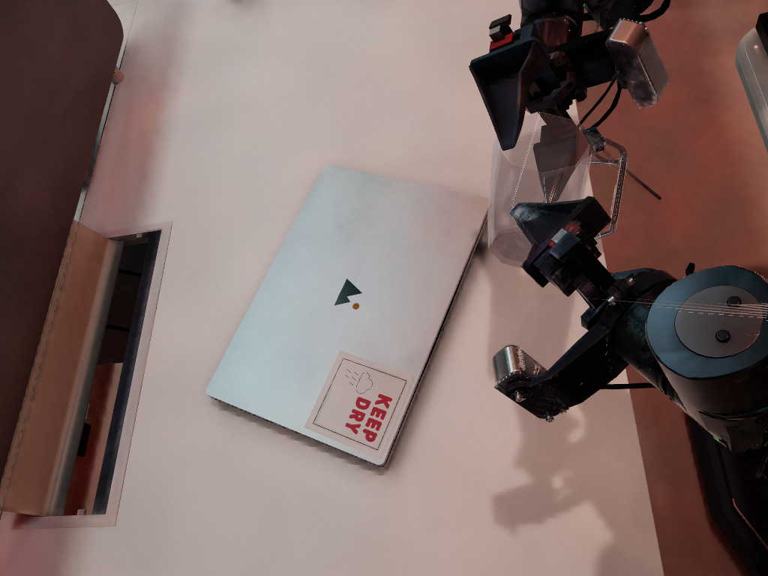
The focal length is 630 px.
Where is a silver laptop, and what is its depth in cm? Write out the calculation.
Position in the image: (352, 250)
Endpoints: (294, 432), (399, 180)
Size in the image = sqrt((399 - 294)^2 + (432 - 180)^2) = 273 px
Real size ≈ 32.0 cm
Distance = focal length * real size / size in the image = 630 * 32.0 / 273 = 73.8 cm
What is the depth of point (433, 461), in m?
0.62
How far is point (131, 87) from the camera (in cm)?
102.2
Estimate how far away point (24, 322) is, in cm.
78.0
